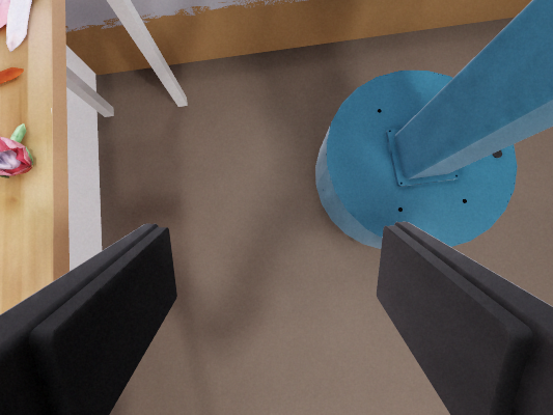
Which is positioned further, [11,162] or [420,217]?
[420,217]

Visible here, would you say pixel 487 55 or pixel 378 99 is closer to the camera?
pixel 487 55

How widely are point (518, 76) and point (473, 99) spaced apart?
0.285 feet

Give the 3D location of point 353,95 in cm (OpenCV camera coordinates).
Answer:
(23.7, -34.5, 83.0)

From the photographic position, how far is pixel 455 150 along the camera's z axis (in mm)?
563

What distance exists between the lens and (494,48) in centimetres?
43.5

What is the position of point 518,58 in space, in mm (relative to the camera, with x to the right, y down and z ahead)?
(355, -219, 399)

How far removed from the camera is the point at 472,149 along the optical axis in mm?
565

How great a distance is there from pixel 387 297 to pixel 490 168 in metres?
0.94

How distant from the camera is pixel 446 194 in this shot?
2.556ft

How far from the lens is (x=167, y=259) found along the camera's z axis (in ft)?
0.23

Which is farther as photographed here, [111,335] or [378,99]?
[378,99]

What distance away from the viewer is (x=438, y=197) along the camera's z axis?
0.78 metres

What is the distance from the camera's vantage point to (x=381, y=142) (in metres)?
0.81

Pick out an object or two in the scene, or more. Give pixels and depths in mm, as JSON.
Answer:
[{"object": "white strip", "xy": [15, 25], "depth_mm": 350}, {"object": "pink strip", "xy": [5, 7], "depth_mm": 357}]

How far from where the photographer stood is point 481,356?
0.04 meters

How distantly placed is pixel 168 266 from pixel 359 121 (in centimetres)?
84.1

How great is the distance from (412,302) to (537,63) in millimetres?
505
